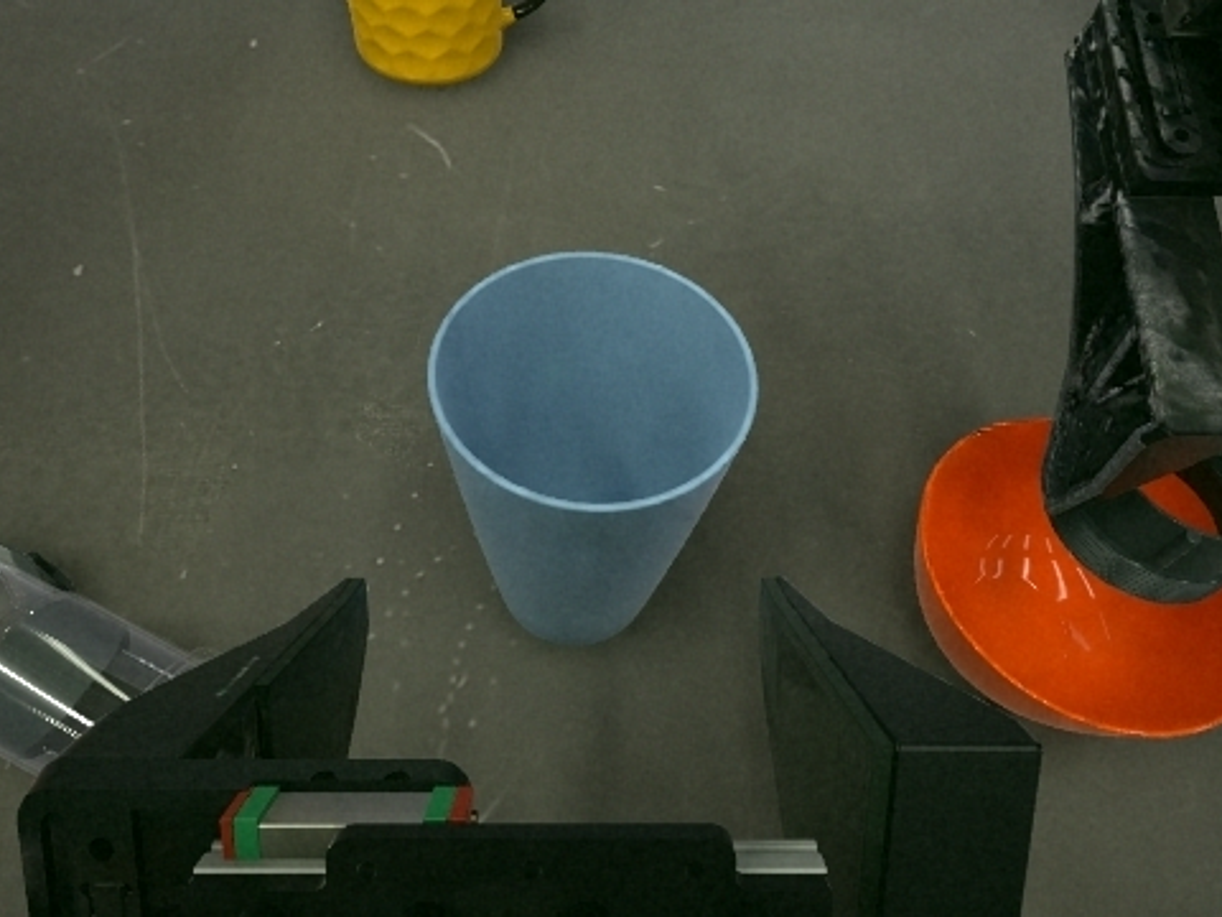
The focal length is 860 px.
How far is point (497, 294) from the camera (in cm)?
24.3
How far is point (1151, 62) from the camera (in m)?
0.186
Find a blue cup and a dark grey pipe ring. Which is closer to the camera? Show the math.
Blue cup: at (607, 375), depth ≈ 28.3 cm
Dark grey pipe ring: at (1126, 546), depth ≈ 23.3 cm
Depths: 23.3 < 28.3
Closer to the camera: dark grey pipe ring
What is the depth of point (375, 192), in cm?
43.7
